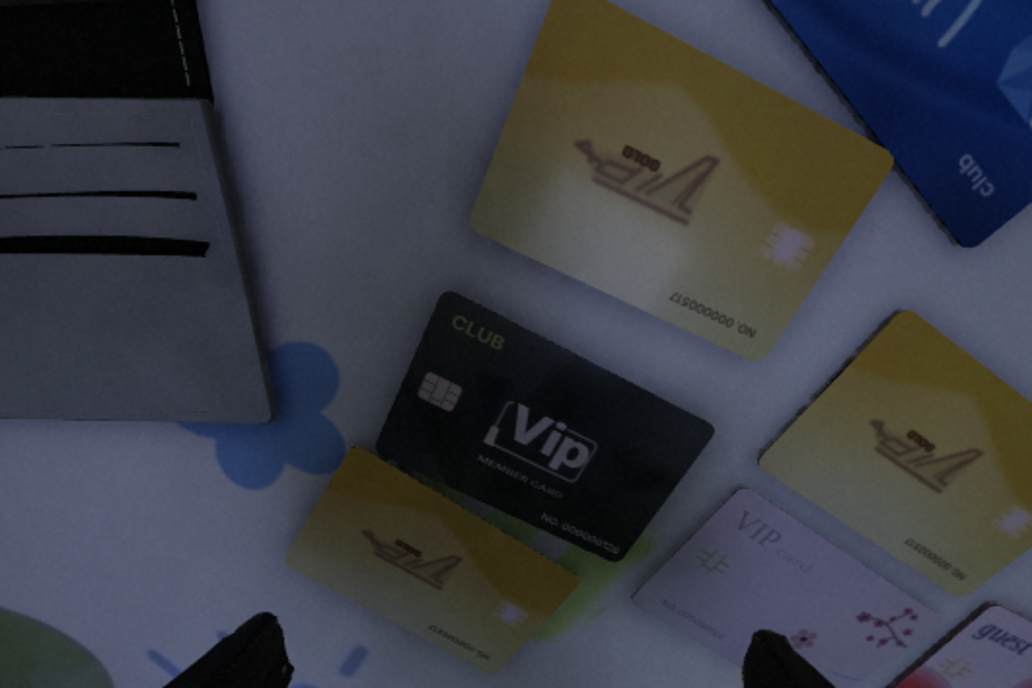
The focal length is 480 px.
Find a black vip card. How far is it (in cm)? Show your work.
Position in the image: (592, 425)
Endpoints: (409, 368), (667, 498)
Span in pixels = √((667 - 409)² + (498 - 368)²) = 289 px
Real span ≈ 8.5 cm
Distance from the camera = focal length × real span / span in pixels = 480 × 8.5 / 289 = 14.1 cm
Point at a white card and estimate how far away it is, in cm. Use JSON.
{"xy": [1023, 667], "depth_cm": 16.0}
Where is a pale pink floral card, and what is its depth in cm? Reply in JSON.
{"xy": [795, 566], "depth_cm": 15.1}
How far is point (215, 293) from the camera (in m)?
0.126
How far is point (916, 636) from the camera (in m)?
0.158
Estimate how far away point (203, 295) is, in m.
0.126
